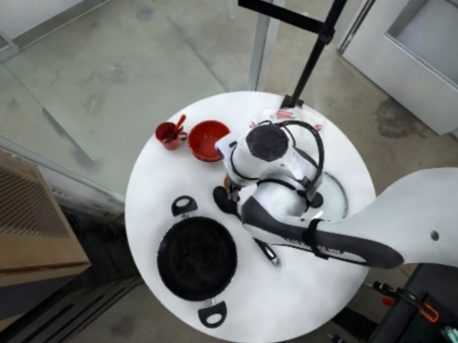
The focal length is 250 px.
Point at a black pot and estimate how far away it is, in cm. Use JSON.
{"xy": [191, 284], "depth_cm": 81.6}
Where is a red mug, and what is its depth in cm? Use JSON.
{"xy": [161, 132], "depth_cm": 95.1}
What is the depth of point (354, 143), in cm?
174.0
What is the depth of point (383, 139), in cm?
174.4
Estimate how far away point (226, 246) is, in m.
0.850
